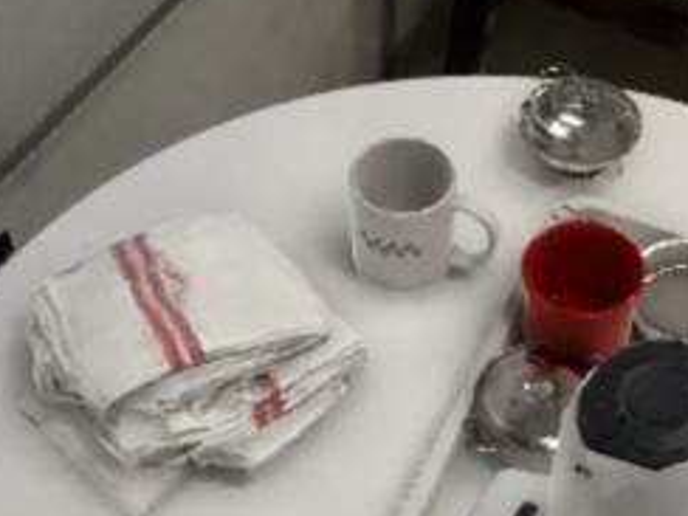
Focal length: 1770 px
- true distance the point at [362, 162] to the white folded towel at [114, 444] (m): 0.29
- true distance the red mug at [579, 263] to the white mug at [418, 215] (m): 0.13
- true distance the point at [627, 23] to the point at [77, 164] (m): 0.68
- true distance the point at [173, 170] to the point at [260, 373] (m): 0.27
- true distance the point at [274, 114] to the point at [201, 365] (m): 0.33
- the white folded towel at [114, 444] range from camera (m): 1.26
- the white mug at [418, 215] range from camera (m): 1.32
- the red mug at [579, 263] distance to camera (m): 1.35
